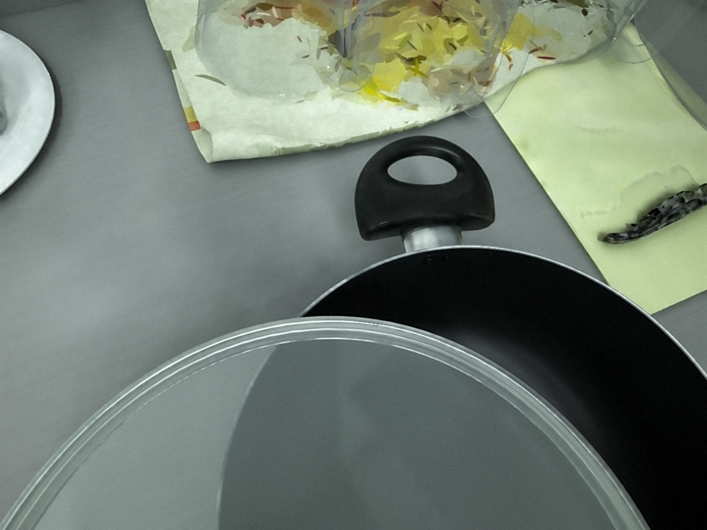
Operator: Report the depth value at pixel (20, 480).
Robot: 28.7 centimeters
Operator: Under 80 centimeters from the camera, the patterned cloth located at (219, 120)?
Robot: yes
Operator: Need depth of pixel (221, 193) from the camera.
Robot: 38.6 centimeters
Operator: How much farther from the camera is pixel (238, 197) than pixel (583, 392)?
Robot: 6.6 centimeters
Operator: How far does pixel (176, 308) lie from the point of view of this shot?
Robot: 34.1 centimeters
